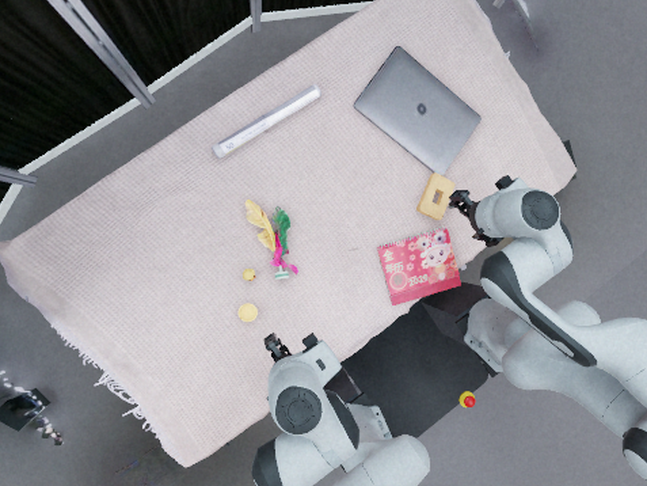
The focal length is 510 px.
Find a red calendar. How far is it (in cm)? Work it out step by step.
Location: (432, 254)
Endpoints: (383, 275), (454, 255)
Apparent size = sqrt((454 - 383)**2 + (275 - 255)**2) = 74 px
Physical size ~ 21.4 cm
Distance = focal length * physical size / apparent size = 510 * 21.4 / 74 = 147.5 cm
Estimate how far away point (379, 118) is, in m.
1.38
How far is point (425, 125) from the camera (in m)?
1.41
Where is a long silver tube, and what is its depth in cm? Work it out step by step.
Location: (223, 144)
Endpoints: (214, 153), (319, 88)
Apparent size = sqrt((319 - 214)**2 + (153 - 88)**2) = 123 px
Physical size ~ 32.0 cm
Distance = focal length * physical size / apparent size = 510 * 32.0 / 123 = 132.7 cm
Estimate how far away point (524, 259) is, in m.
0.90
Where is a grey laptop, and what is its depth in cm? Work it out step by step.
Location: (391, 106)
Endpoints: (374, 75), (462, 146)
Apparent size = sqrt((462 - 374)**2 + (146 - 75)**2) = 113 px
Physical size ~ 31.3 cm
Distance = focal length * physical size / apparent size = 510 * 31.3 / 113 = 141.3 cm
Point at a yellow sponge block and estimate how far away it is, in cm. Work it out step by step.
Location: (429, 209)
Endpoints: (428, 215), (444, 176)
Apparent size = sqrt((444 - 428)**2 + (215 - 176)**2) = 42 px
Physical size ~ 11.9 cm
Distance = focal length * physical size / apparent size = 510 * 11.9 / 42 = 144.5 cm
